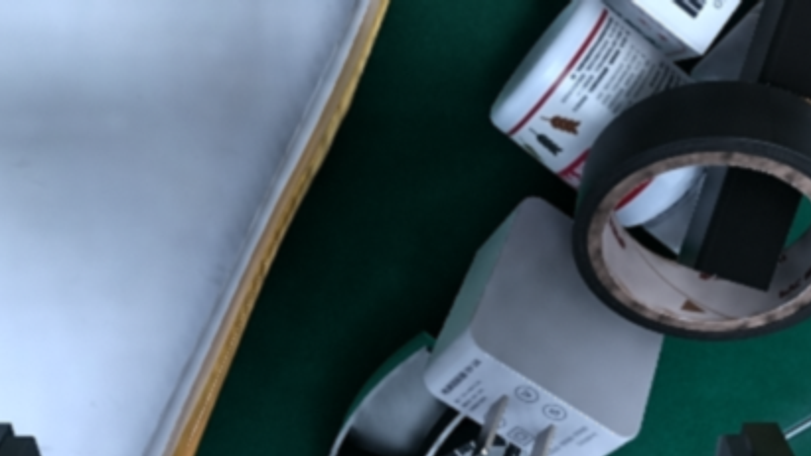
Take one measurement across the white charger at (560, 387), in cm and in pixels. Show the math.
True size ≈ 5.4 cm
Edges: (469, 270), (610, 451)
Size in pixels = √((610 - 469)² + (451 - 270)²) = 229 px
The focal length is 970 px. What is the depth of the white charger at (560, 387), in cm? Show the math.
Depth = focal length × true size / size in pixels = 970 × 5.4 / 229 = 22.9 cm
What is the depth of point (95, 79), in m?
0.231
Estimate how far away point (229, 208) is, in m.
0.240
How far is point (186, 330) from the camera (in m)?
0.247
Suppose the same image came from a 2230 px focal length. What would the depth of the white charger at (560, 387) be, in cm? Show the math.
Depth = focal length × true size / size in pixels = 2230 × 5.4 / 229 = 52.6 cm
